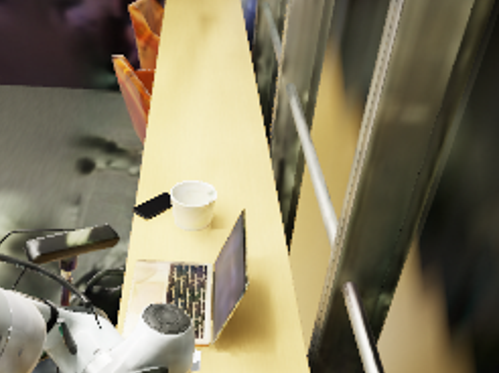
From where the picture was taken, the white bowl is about 1.7 meters away.
